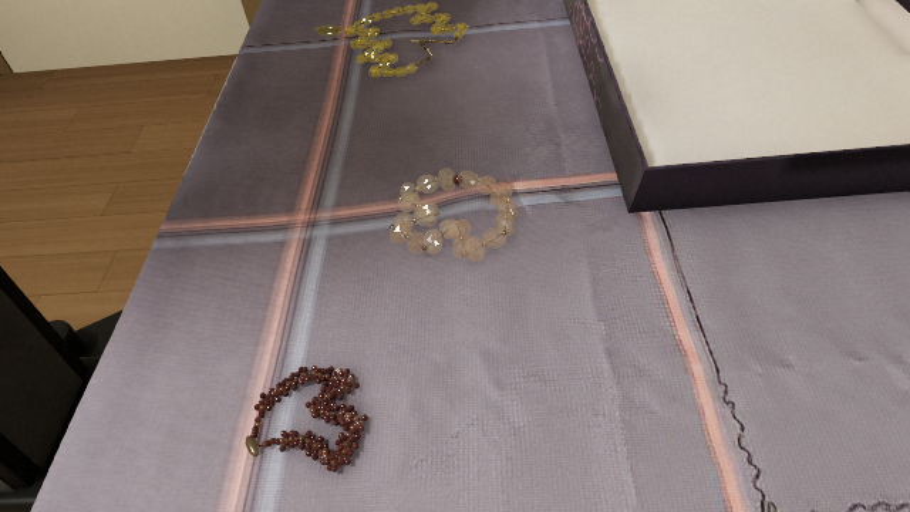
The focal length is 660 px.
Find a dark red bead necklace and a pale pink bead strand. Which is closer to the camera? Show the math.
Dark red bead necklace: at (346, 377), depth ≈ 26.4 cm
Pale pink bead strand: at (397, 232), depth ≈ 31.2 cm
Compare the depths: 26.4 < 31.2
Closer to the camera: dark red bead necklace
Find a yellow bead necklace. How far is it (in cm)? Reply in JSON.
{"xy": [438, 17], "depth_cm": 46.8}
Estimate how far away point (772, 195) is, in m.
0.312
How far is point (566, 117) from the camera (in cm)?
37.9
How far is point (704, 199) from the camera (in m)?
0.313
